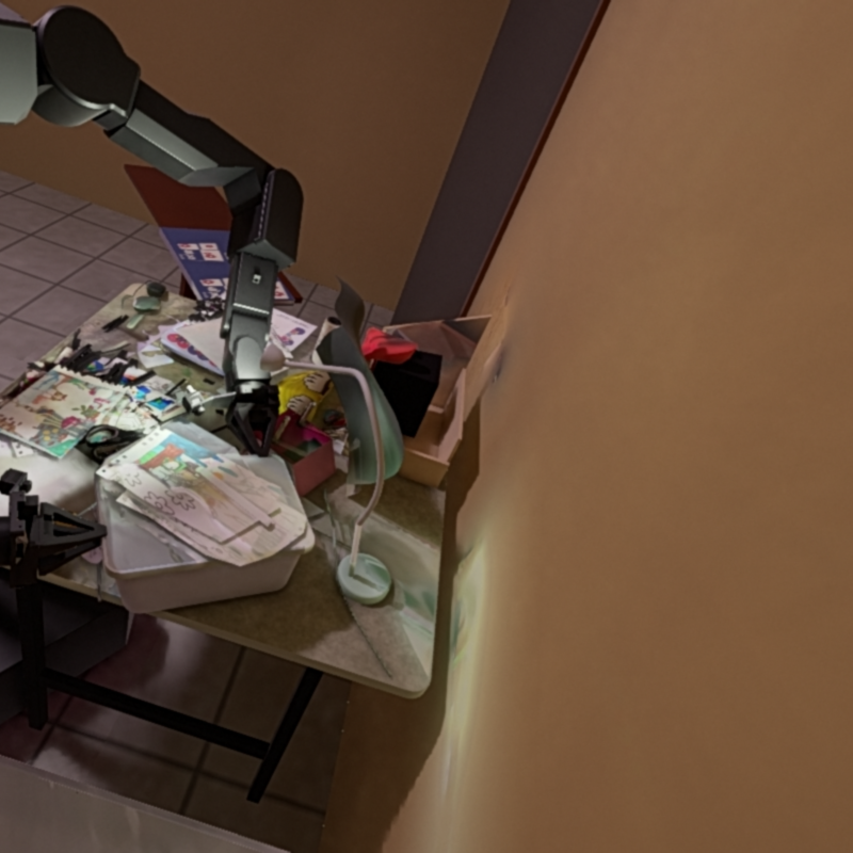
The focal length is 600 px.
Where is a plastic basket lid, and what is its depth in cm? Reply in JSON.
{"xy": [139, 554], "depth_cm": 71.6}
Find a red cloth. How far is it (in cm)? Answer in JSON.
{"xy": [387, 349], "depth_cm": 112.8}
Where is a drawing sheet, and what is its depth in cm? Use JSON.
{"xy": [287, 526], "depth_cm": 80.9}
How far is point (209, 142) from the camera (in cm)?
94.6
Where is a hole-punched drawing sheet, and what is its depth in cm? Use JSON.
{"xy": [218, 520], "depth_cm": 77.6}
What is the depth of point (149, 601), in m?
0.76
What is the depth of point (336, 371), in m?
0.84
